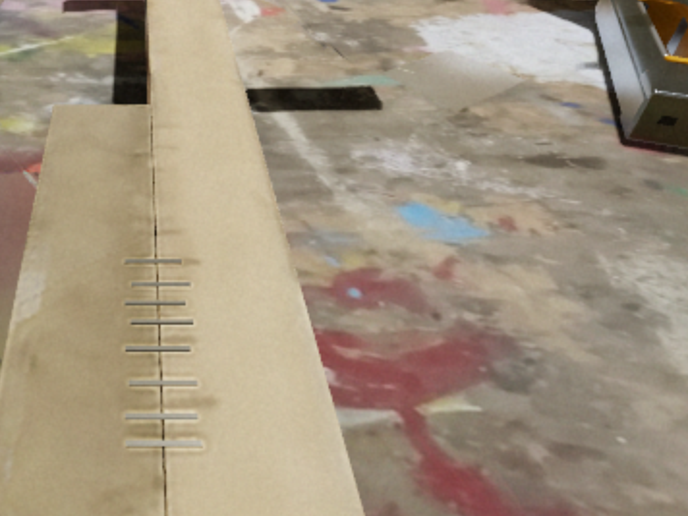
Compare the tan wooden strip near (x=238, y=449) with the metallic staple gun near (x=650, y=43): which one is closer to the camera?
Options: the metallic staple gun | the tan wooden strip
the tan wooden strip
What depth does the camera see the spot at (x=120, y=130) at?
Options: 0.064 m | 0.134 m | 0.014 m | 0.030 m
0.134 m
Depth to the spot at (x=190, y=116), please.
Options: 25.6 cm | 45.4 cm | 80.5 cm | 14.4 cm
14.4 cm
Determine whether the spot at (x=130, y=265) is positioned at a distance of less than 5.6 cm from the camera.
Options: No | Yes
No
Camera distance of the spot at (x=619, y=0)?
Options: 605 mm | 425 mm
425 mm
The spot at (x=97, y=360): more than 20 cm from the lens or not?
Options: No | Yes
No
